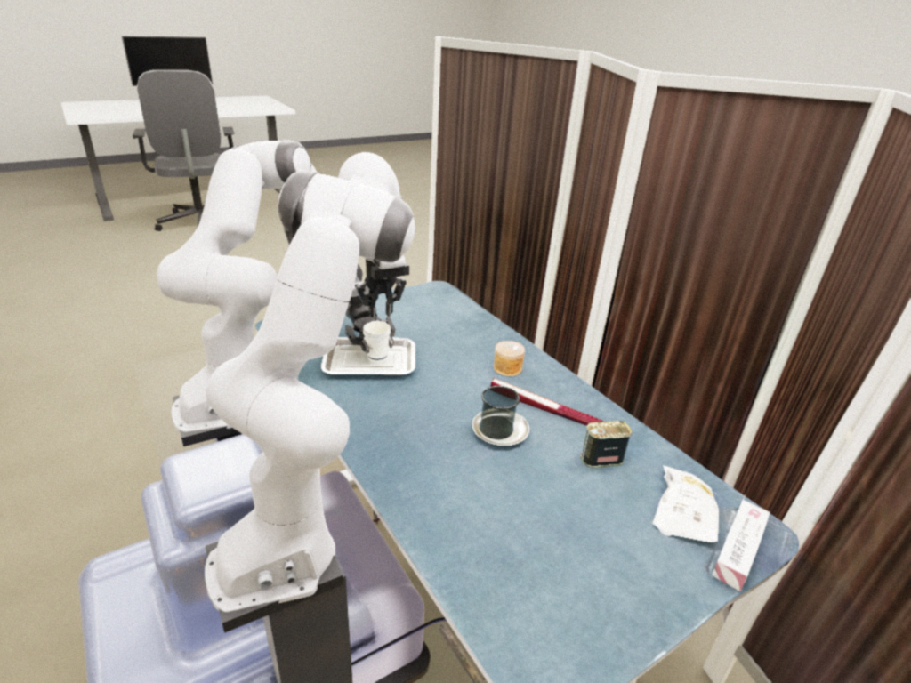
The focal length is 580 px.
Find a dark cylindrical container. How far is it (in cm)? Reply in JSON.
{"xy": [497, 421], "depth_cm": 136.4}
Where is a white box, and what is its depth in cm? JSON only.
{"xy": [743, 547], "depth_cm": 110.5}
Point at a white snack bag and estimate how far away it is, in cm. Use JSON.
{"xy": [689, 494], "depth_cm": 121.9}
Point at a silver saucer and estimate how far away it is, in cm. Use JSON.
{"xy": [519, 432], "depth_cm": 141.9}
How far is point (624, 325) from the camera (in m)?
1.72
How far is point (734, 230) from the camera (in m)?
1.53
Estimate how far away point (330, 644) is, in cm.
113.0
